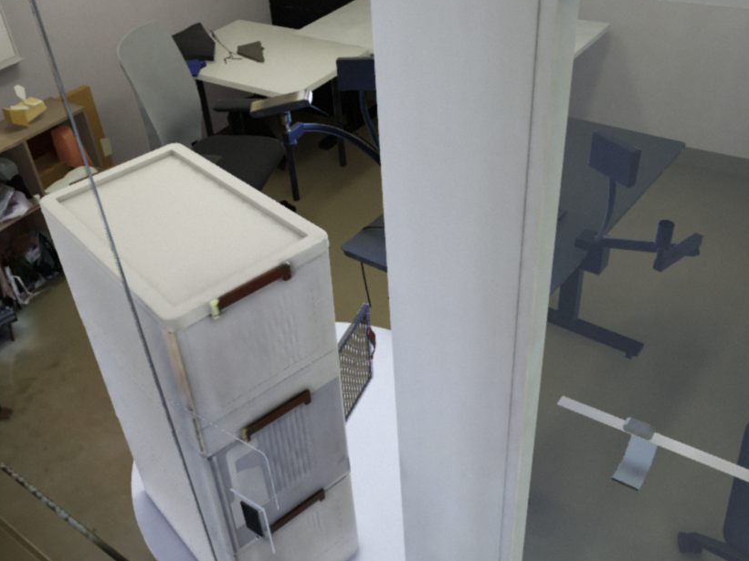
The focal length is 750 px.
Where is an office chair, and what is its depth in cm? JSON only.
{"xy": [257, 166], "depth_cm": 343.2}
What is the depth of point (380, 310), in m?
3.354
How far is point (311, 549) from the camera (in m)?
1.498
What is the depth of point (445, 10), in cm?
61.1
